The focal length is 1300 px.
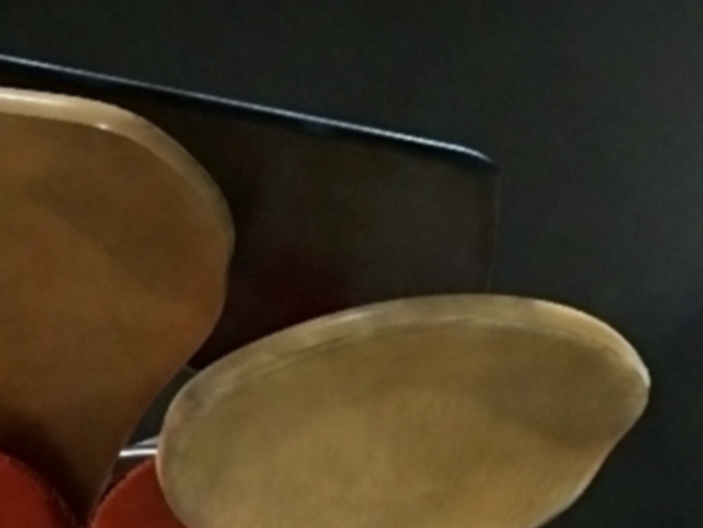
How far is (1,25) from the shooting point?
0.410 m

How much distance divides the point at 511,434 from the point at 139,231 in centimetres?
5.5

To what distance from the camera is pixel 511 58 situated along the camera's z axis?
0.400 metres

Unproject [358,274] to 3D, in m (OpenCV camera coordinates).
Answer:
(0.001, 0.001, 0.159)

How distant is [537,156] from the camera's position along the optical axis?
0.398 metres

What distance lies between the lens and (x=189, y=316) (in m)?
0.168

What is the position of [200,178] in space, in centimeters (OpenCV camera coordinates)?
(-1.5, -0.9, 13.1)

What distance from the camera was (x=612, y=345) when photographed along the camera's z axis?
0.447 ft

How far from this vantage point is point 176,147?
125 millimetres

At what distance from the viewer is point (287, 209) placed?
0.468 ft

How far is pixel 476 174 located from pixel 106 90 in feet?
0.114

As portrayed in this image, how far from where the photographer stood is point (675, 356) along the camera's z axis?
0.394m

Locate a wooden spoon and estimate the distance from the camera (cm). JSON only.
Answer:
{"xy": [362, 489], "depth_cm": 18.1}

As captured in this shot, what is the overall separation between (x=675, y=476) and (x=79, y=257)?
277mm

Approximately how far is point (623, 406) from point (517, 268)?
0.245 m
